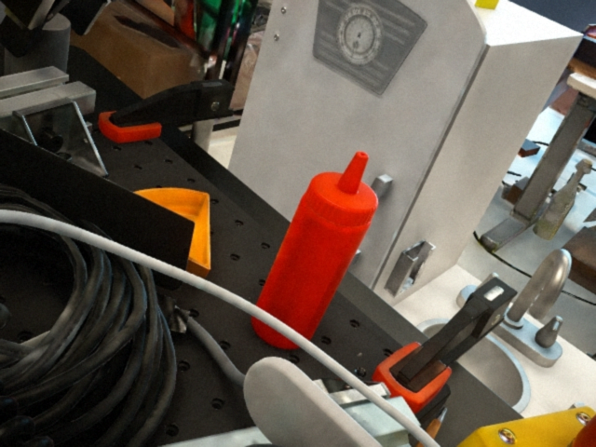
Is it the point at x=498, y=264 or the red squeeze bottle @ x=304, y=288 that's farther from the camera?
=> the point at x=498, y=264
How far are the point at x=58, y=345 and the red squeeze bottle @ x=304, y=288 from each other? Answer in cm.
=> 11.1 cm
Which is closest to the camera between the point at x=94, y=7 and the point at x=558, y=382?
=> the point at x=94, y=7
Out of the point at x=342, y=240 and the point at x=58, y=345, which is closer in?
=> the point at x=58, y=345
